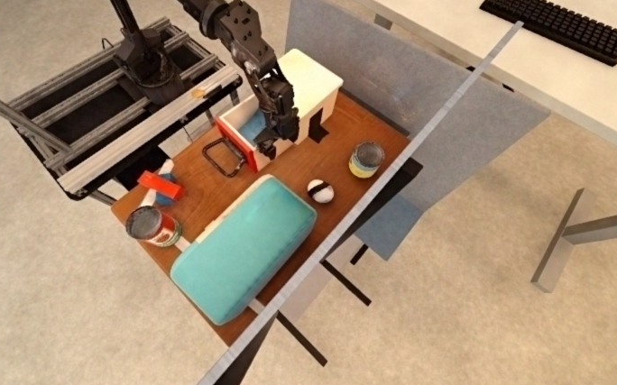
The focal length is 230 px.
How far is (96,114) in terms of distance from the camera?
592mm

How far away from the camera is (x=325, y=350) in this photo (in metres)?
0.958

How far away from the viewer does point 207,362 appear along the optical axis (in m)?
0.903

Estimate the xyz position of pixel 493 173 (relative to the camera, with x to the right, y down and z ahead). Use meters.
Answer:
(1.023, -0.097, 1.372)

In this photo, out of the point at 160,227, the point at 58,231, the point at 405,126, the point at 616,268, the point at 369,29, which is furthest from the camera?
the point at 616,268

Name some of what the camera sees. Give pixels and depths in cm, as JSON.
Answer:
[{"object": "keyboard", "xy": [559, 28], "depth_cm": 67.5}, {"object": "drawer", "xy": [227, 119], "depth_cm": 49.7}, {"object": "red block", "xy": [170, 190], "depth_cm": 45.3}]

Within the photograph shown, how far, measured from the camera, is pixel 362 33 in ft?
1.839

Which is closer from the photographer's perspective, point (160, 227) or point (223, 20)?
point (223, 20)

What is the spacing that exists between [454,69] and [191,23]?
1922 millimetres

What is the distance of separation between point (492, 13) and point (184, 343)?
1554mm

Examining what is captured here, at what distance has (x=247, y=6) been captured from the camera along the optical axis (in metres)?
0.295

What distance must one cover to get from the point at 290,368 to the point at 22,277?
127.2cm

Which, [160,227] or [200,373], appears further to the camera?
[200,373]

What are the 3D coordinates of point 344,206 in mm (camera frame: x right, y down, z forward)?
(75, 32, 514)

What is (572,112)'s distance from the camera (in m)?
0.598

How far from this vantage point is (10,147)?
3.973 ft

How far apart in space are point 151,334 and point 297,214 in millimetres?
1046

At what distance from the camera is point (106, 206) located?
112.3 centimetres
